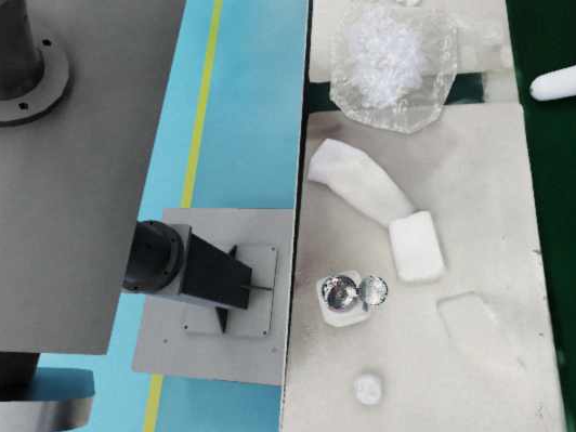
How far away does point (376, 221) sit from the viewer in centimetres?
57.0

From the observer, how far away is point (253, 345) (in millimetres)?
1031

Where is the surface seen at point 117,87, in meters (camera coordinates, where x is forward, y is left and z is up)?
(0.238, 0.105, 0.079)

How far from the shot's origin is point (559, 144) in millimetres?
565

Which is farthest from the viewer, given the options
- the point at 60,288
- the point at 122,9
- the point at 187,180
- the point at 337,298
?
the point at 187,180

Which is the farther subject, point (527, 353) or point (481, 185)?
point (481, 185)

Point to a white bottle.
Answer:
(351, 302)

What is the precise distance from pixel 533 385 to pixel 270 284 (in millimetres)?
708

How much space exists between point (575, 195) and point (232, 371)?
2.893 ft

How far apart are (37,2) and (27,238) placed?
14.1 cm

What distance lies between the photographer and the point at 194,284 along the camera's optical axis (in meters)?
0.764

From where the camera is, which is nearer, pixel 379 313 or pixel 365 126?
pixel 379 313

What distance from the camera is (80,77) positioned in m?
0.229

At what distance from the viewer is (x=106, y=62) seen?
0.238m

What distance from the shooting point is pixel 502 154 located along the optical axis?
22.04 inches

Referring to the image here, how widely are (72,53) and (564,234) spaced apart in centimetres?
61.8

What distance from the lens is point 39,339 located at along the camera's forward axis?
190 mm

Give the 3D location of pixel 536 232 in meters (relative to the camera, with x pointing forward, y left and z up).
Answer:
(0.513, -0.354, -0.023)
